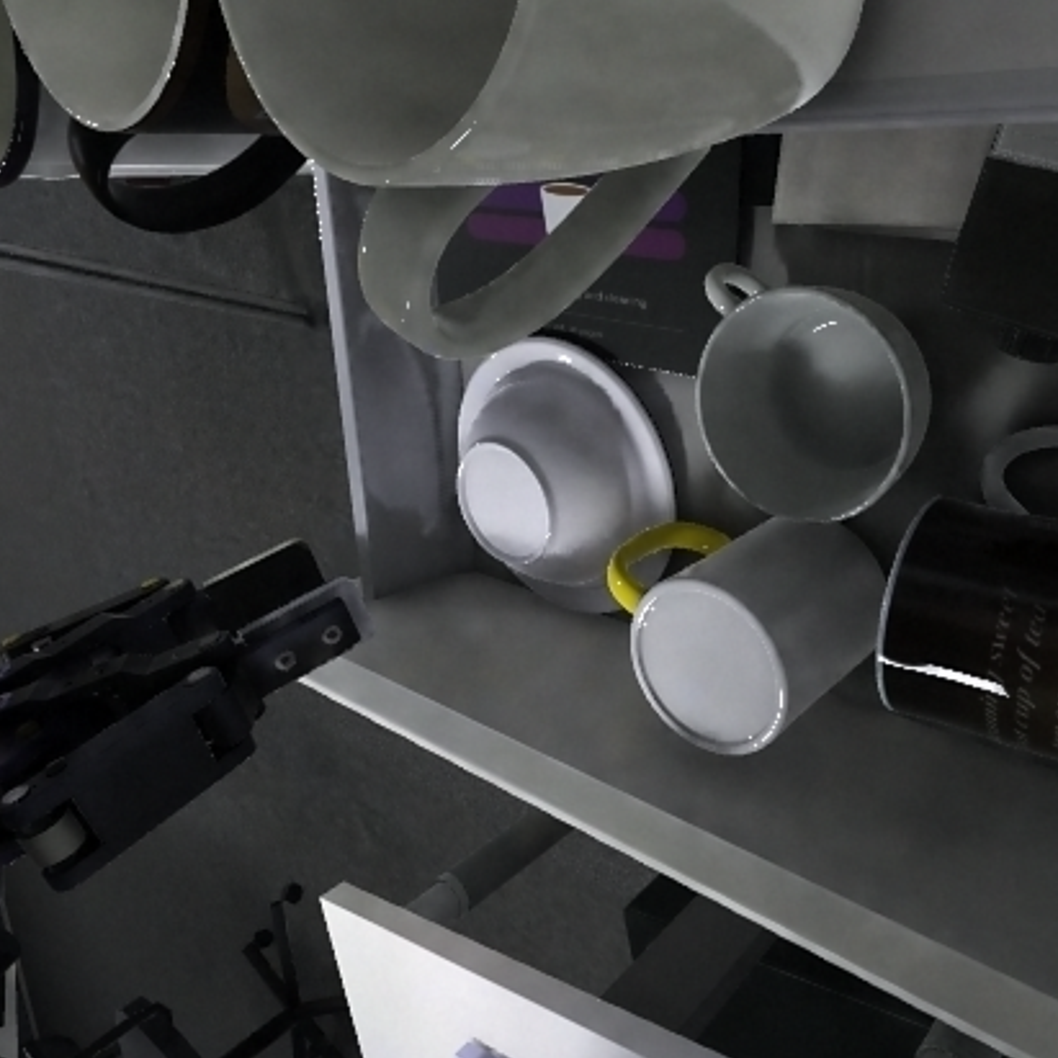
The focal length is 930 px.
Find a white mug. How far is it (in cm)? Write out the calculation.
Position in the image: (714, 619)
Opposite edges: (744, 532), (754, 751)
Size in pixels = sqrt((754 - 744)^2 + (751 - 532)^2) = 219 px
Actual size ≈ 9.7 cm
Distance = focal length * actual size / size in pixels = 930 * 9.7 / 219 = 41.2 cm
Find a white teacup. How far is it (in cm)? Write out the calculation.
Position in the image: (781, 395)
Opposite edges: (697, 377), (926, 430)
Size in pixels = sqrt((926 - 697)^2 + (430 - 377)^2) = 235 px
Actual size ≈ 9.9 cm
Distance = focal length * actual size / size in pixels = 930 * 9.9 / 235 = 39.2 cm
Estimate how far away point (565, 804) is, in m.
0.408
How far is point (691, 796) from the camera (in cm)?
39.3
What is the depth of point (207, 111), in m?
0.192
